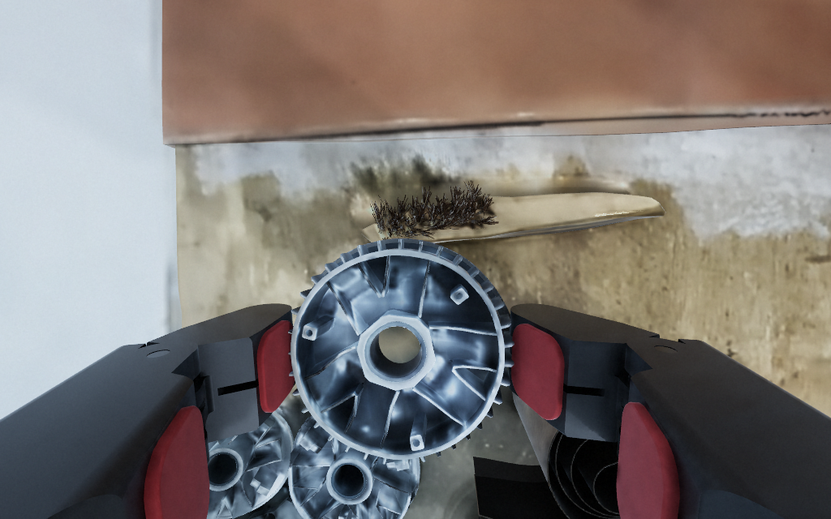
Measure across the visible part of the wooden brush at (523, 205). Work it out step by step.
Actual size ≈ 19.2 cm
Opposite edges: (374, 218), (644, 196)
Size in the image = √((644 - 374)² + (218 - 196)²) = 271 px
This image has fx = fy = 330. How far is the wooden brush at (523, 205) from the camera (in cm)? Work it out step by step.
Depth = focal length × actual size / size in the image = 330 × 19.2 / 271 = 23.4 cm
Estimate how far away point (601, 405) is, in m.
0.12
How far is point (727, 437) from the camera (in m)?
0.06
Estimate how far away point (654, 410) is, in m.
0.08
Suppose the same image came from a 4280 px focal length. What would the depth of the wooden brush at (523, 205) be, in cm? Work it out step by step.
Depth = focal length × actual size / size in the image = 4280 × 19.2 / 271 = 303.2 cm
